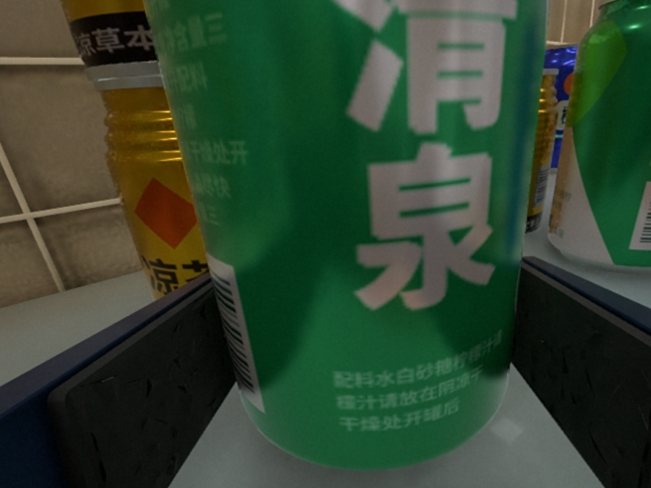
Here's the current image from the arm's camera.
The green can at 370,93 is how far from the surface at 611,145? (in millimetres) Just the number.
157
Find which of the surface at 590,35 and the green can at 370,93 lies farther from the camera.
surface at 590,35
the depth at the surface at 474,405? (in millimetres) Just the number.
64
